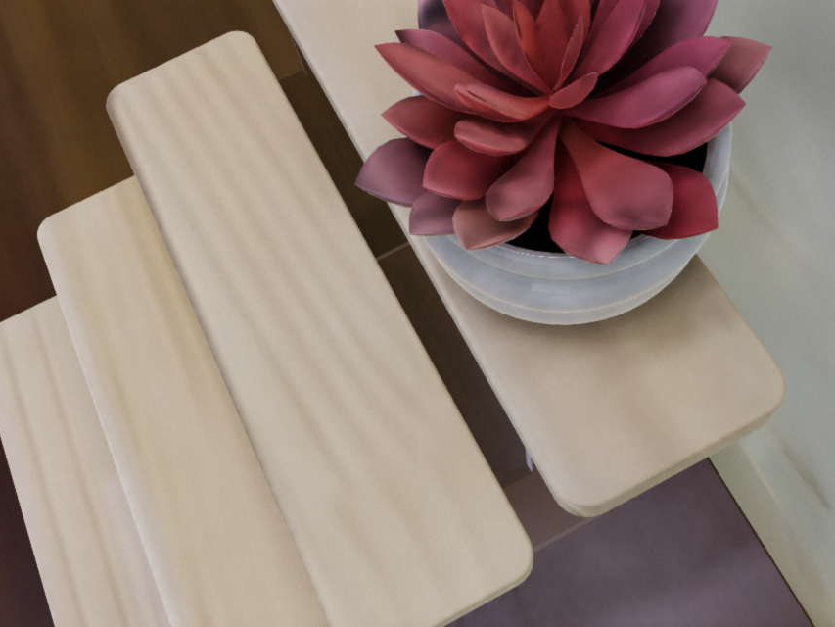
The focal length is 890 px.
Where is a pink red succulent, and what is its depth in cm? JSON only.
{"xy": [579, 213], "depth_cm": 15.1}
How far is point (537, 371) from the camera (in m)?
0.190
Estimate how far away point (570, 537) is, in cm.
36.0
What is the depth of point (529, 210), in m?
0.136
